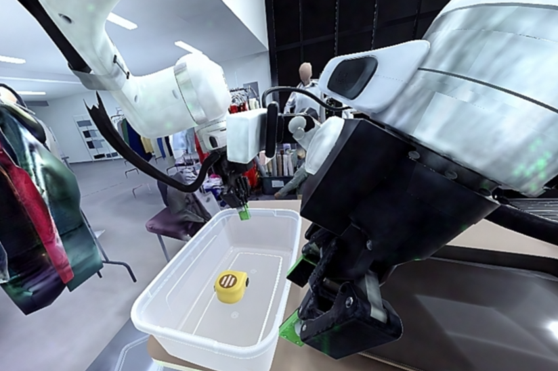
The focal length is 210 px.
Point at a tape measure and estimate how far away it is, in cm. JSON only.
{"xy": [226, 292], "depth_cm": 38.2}
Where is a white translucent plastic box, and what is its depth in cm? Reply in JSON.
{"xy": [189, 328], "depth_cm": 36.6}
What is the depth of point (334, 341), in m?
0.124
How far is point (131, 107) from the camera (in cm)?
31.3
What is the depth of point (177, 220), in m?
1.359
